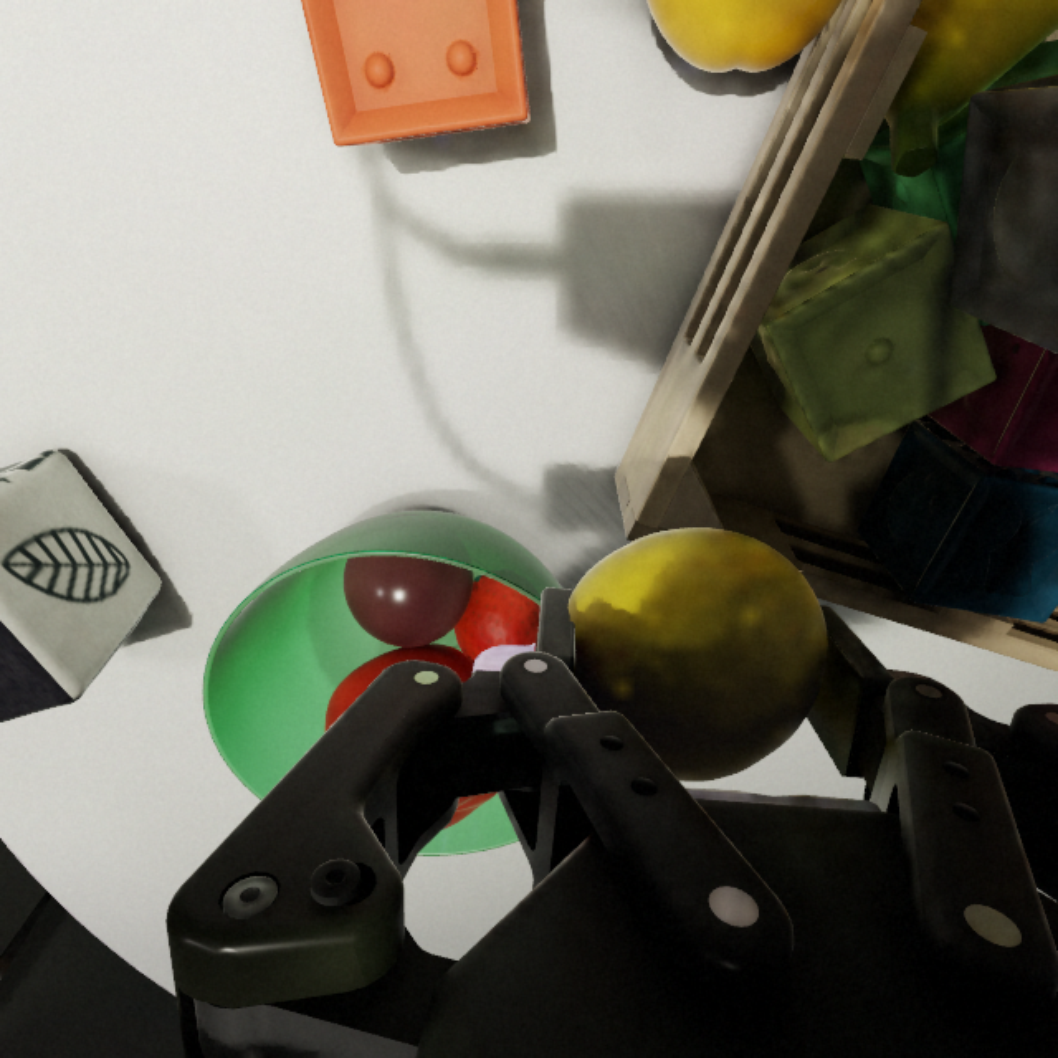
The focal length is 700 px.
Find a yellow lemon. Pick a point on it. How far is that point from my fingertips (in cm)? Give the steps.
Where the fingertips would meet: pixel (676, 625), depth ≈ 17.0 cm
Yellow lemon: pixel (691, 685), depth ≈ 12.9 cm
Forward = object depth - fingertip depth = 12.9 - 17.0 = -4.1 cm
Right of the fingertips ≈ -0.6 cm
Down from the fingertips ≈ 0.5 cm
Total distance = √(forward² + right² + down²) = √((-4.1)² + (-0.6)² + 0.5²) = 4.2 cm
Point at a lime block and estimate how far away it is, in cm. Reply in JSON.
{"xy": [900, 341], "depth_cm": 21.2}
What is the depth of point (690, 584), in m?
0.135
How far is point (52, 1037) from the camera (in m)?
0.784
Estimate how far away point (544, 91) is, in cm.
22.8
